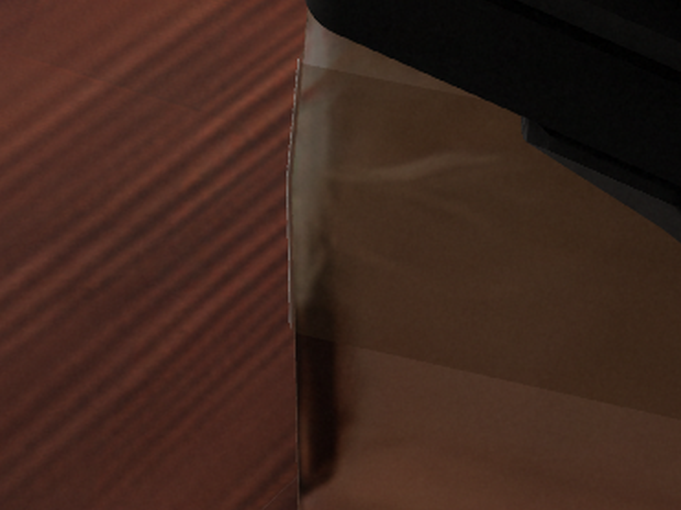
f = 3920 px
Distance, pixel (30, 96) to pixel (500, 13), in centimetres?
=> 31
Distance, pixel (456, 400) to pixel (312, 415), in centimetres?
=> 2
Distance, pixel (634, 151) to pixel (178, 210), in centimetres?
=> 26
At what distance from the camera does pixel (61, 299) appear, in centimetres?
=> 64
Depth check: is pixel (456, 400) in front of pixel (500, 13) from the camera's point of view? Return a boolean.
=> false
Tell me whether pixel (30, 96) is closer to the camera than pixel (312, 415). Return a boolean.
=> false
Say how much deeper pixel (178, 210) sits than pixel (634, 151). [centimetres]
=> 25
